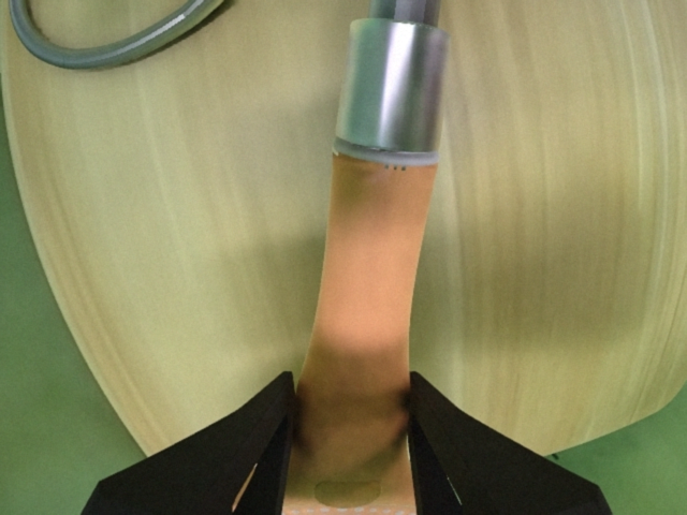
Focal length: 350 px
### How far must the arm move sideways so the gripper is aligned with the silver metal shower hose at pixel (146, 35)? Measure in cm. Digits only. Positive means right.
-11.6

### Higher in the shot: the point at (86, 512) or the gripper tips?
the gripper tips

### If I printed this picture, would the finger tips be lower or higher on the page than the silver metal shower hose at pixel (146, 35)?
lower

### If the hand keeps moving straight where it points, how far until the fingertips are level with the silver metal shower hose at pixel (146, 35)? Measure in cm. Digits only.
9.0

